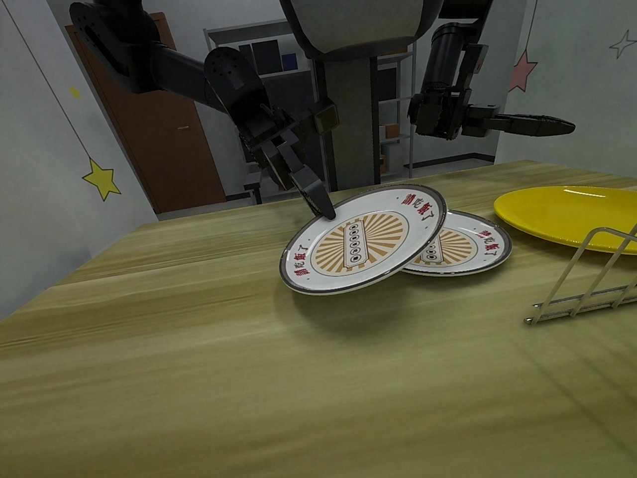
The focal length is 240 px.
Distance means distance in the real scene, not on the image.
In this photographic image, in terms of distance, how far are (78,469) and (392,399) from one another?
20.9 cm

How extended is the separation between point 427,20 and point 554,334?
42.8 cm

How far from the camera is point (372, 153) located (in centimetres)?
62.8

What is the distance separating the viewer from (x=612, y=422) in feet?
0.444

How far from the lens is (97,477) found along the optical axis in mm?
148

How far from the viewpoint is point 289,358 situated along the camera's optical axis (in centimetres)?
20.2

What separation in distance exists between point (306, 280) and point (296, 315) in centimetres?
4.3

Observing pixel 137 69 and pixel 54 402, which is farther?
pixel 137 69

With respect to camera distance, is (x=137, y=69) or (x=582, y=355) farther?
(x=137, y=69)

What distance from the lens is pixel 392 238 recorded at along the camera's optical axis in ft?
0.750

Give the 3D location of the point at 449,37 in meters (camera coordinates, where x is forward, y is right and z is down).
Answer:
(0.592, 0.326, -0.502)

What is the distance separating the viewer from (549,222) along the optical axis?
318 millimetres

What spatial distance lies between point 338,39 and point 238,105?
0.638ft

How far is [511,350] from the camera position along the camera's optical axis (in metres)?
0.180

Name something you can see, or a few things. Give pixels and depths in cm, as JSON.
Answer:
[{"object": "wire plate rack", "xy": [607, 229], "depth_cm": 13.7}, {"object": "white patterned plate", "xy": [340, 250], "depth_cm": 25.6}]

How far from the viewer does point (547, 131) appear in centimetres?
42.8

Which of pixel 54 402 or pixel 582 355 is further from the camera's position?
pixel 54 402

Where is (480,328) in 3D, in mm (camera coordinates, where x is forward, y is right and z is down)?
(201, 137, 75)
